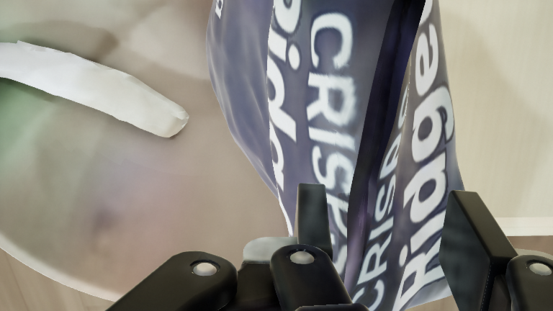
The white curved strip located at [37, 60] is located 30.3 centimetres from the end effector's fingertips.
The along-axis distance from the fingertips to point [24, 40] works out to 24.7 centimetres.
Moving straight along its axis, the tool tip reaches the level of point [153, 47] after 28.5 centimetres.
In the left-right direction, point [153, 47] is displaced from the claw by 11.8 centimetres to the left.
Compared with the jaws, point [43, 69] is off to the left.
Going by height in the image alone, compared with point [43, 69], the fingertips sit lower.
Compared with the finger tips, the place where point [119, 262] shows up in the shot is lower.
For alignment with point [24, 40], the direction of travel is left.
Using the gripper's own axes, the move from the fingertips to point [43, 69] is 17.9 centimetres to the left, 1.7 centimetres down and 24.1 centimetres forward.
